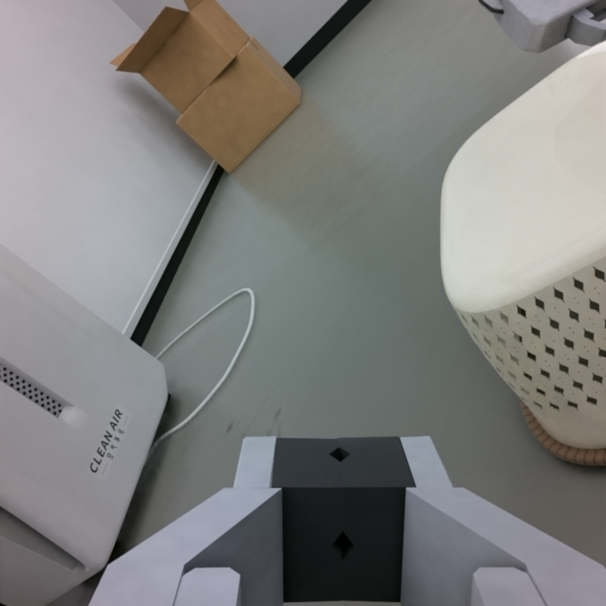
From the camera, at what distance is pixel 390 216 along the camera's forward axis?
96.7 cm

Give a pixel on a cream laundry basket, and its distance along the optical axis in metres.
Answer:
(517, 196), 0.404 metres

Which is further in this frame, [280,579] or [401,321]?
[401,321]

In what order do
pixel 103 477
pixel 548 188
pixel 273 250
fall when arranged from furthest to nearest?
pixel 273 250, pixel 103 477, pixel 548 188

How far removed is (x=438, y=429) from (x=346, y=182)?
0.797 meters

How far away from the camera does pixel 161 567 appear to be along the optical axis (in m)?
0.060

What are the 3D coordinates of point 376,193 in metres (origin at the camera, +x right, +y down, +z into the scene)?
(0.134, -0.200, 1.083)

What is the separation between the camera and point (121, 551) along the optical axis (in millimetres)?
881

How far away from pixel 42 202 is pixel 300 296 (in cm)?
104.2

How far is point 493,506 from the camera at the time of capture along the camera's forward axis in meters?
0.072

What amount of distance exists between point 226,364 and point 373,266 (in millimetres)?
347

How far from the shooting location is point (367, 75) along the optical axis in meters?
1.811

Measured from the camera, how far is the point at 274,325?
1025mm

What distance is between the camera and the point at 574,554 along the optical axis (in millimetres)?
62

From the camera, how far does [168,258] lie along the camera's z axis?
197.7 cm

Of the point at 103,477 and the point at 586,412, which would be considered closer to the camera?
the point at 586,412

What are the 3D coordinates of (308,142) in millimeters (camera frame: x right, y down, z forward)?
(17, -486, 1799)

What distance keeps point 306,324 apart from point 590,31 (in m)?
0.555
